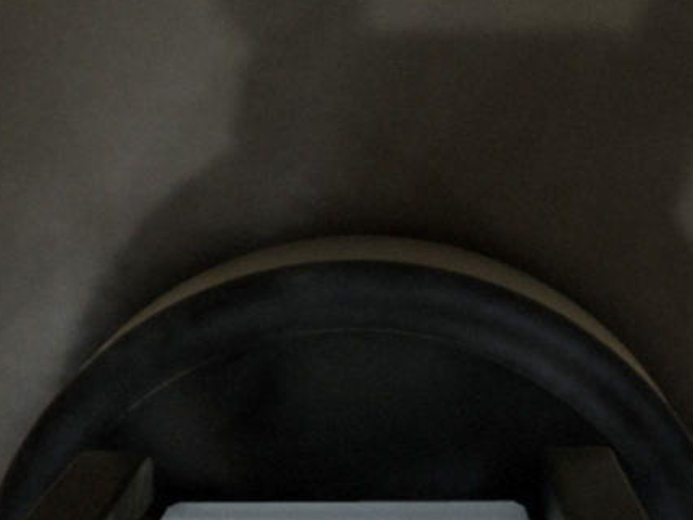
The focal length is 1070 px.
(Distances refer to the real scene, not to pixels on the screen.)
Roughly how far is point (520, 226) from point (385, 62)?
28mm

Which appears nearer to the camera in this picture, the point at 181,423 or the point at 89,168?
the point at 181,423

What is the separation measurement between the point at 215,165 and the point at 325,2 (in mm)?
25

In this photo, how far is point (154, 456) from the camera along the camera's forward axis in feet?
0.391

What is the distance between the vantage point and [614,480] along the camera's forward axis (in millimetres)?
98

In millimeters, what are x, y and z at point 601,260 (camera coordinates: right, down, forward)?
(34, 0, 139)

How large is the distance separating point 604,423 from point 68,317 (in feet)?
0.234

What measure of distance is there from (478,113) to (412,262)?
0.025 m

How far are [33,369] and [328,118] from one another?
5.2 cm

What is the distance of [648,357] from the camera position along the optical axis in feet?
0.462

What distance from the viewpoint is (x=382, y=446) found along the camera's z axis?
11.3 cm

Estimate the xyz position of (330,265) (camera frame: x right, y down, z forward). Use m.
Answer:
(-0.002, 0.001, 0.123)

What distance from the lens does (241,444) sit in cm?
11.6

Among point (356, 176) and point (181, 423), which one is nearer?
point (181, 423)

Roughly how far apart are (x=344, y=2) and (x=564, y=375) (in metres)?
0.054

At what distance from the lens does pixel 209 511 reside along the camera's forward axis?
10.2 cm

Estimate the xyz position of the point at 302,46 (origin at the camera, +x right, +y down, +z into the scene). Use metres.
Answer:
(-0.006, -0.027, 0.137)

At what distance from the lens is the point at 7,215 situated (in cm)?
14.3

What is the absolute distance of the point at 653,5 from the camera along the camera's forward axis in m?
0.133

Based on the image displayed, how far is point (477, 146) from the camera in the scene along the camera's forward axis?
5.42 inches
